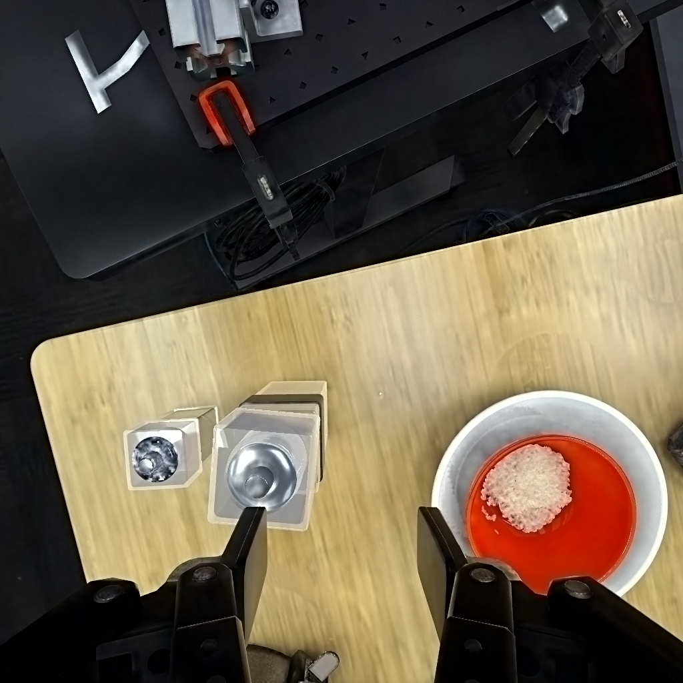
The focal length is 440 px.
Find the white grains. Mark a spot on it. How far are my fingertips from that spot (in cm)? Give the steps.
Where the fingertips would meet: pixel (342, 531), depth ≈ 14.8 cm
White grains: pixel (509, 506), depth ≈ 33.2 cm
Forward = object depth - fingertip depth = 33.2 - 14.8 = 18.4 cm
Right of the fingertips ≈ 12.6 cm
Down from the fingertips ≈ 6.1 cm
Straight-line distance = sqrt(forward^2 + right^2 + down^2) = sqrt(18.4^2 + 12.6^2 + 6.1^2) = 23.1 cm
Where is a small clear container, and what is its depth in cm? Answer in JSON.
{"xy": [185, 451], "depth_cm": 26.9}
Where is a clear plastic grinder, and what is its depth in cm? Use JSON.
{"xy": [284, 449], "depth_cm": 19.2}
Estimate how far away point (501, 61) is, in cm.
33.4
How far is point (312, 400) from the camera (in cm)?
25.2
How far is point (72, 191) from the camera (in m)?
0.336
